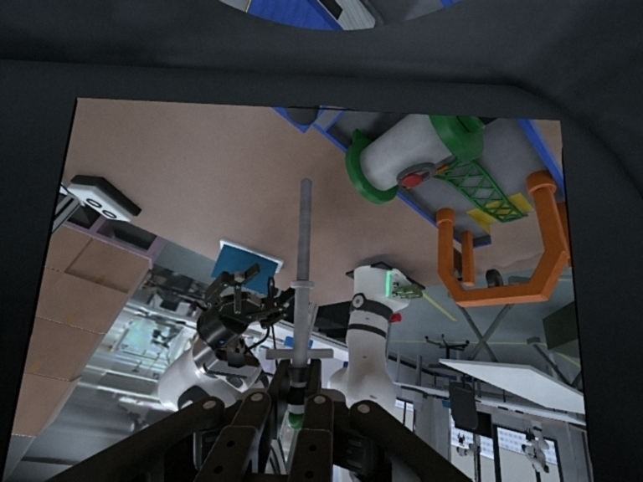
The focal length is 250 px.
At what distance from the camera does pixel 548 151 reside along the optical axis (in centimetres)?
19.3

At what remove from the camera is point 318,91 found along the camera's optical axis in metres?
0.016

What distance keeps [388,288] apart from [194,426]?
0.689 meters

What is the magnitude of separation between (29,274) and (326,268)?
978mm

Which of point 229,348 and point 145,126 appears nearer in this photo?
point 229,348

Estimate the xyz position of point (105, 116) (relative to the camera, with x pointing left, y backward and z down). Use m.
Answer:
(0.485, -0.566, -0.279)

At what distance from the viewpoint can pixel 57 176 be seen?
15 millimetres

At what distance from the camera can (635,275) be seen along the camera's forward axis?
0.048ft

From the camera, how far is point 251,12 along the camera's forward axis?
113 millimetres

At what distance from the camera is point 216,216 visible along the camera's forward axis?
0.840m

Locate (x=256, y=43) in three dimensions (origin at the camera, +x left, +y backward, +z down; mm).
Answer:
(4, -15, -12)

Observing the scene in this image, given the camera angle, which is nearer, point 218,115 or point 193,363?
point 193,363

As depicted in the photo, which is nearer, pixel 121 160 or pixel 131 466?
pixel 131 466

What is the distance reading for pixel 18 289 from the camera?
1.4cm

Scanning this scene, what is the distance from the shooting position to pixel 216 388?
1.539 ft

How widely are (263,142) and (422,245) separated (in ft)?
1.588

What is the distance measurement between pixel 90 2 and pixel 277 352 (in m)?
0.153
